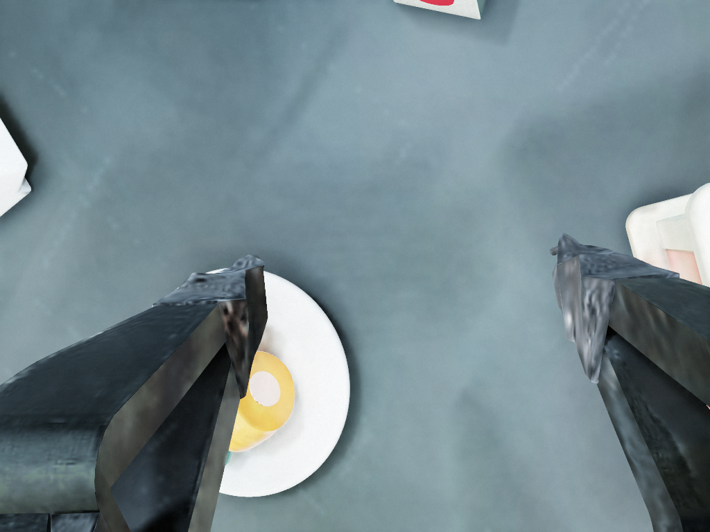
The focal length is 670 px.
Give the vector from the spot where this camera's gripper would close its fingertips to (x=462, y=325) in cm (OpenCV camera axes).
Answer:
(3.3, 2.5, 12.4)

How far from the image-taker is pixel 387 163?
28.2cm

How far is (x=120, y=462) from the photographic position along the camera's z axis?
8.3cm

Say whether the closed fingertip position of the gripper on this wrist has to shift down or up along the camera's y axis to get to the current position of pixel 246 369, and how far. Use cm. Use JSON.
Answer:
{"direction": "down", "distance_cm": 2.2}

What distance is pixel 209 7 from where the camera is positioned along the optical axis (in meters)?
0.30

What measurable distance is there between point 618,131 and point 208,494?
0.21m

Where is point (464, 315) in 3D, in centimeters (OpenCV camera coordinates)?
(4.5, 2.0, 27.6)

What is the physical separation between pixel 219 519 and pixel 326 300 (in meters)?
0.12

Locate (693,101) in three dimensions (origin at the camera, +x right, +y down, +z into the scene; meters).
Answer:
(0.127, -0.062, 0.252)

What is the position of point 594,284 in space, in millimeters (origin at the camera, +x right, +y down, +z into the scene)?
(44, 3, 124)

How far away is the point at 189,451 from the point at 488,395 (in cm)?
18.1

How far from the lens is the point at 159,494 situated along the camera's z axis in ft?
0.36

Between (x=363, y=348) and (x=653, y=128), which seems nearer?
(x=653, y=128)

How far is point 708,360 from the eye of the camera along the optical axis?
3.60 inches

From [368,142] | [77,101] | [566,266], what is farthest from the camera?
[77,101]

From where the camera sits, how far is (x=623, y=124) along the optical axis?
258mm

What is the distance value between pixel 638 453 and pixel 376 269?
0.18 meters

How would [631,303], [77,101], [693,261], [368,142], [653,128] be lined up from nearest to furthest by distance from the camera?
1. [631,303]
2. [693,261]
3. [653,128]
4. [368,142]
5. [77,101]

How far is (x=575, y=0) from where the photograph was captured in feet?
0.85

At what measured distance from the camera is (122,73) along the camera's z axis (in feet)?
1.02

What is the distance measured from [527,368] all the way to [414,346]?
0.153ft

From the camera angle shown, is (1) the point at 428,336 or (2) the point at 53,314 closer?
(1) the point at 428,336

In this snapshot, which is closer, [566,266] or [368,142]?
[566,266]

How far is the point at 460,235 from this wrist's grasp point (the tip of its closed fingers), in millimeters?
127

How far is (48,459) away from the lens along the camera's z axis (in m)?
0.08

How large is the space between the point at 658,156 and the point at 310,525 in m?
0.21

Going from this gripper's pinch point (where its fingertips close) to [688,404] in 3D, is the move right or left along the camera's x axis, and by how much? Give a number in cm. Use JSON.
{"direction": "right", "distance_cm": 4.7}
